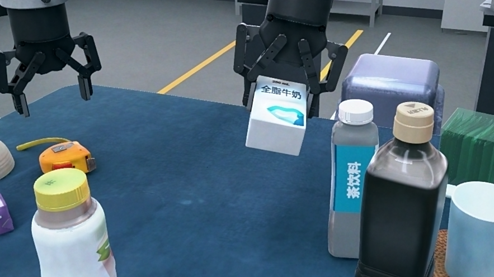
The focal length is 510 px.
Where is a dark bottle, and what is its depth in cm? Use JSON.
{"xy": [386, 224], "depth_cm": 44.2}
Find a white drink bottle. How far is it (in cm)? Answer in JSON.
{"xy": [76, 267], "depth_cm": 41.4}
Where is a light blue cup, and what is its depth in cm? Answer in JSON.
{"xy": [476, 228], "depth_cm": 55.6}
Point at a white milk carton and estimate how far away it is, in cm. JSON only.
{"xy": [280, 97], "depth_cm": 62.5}
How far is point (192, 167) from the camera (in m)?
0.846
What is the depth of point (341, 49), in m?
0.619
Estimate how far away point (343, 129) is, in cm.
58.5
